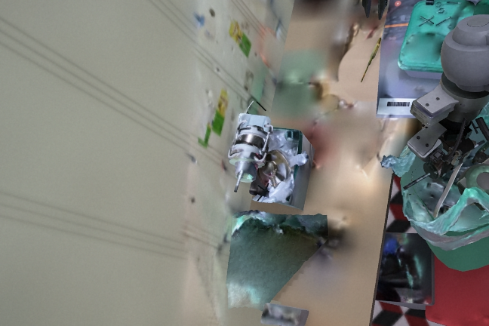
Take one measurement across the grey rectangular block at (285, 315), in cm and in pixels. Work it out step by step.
Real size ≈ 10.1 cm
Edges: (262, 312), (307, 319)
Size in the image = √((307 − 262)² + (319 − 312)²) = 46 px
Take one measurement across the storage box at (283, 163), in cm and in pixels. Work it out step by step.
Real size ≈ 16.7 cm
Edges: (276, 202), (290, 129)
Size in the image = √((290 − 276)² + (202 − 129)²) = 74 px
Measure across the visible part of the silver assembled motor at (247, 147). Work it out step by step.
Real size ≈ 8.3 cm
Edges: (231, 143), (266, 153)
Size in the image = √((266 − 231)² + (153 − 143)²) = 36 px
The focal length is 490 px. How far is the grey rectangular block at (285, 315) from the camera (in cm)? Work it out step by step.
Distance from the camera = focal length × real size ÷ size in the image = 490 × 10.1 ÷ 46 = 107.6 cm
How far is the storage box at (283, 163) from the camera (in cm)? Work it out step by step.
Distance from the camera = focal length × real size ÷ size in the image = 490 × 16.7 ÷ 74 = 110.6 cm
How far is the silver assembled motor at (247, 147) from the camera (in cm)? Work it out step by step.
Distance from the camera = focal length × real size ÷ size in the image = 490 × 8.3 ÷ 36 = 113.0 cm
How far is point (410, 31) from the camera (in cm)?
112.0
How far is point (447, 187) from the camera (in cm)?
88.2
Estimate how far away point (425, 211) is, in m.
0.941
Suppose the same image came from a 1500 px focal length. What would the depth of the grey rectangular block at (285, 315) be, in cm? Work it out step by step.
Distance from the camera = focal length × real size ÷ size in the image = 1500 × 10.1 ÷ 46 = 329.3 cm
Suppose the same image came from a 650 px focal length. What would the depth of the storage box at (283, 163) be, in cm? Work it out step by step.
Distance from the camera = focal length × real size ÷ size in the image = 650 × 16.7 ÷ 74 = 146.7 cm
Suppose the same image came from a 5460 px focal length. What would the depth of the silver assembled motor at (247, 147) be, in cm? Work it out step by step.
Distance from the camera = focal length × real size ÷ size in the image = 5460 × 8.3 ÷ 36 = 1258.8 cm
